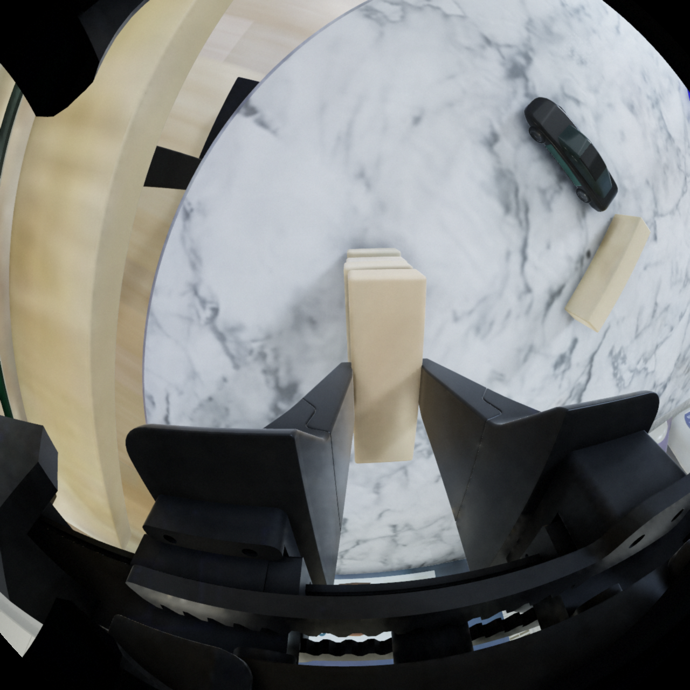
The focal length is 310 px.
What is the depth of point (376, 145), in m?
0.13
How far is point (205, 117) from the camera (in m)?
0.67
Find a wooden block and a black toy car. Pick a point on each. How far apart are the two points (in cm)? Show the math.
Wooden block: pixel (390, 366), depth ≈ 10.0 cm
Black toy car: pixel (559, 145), depth ≈ 10.8 cm
Offset across the image ≈ 14.5 cm
Depth offset = 10.8 − 10.0 = 0.8 cm
Total distance = √(offset across the image² + depth offset²) = √(14.5² + 0.8²) = 14.5 cm
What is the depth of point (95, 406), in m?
0.12
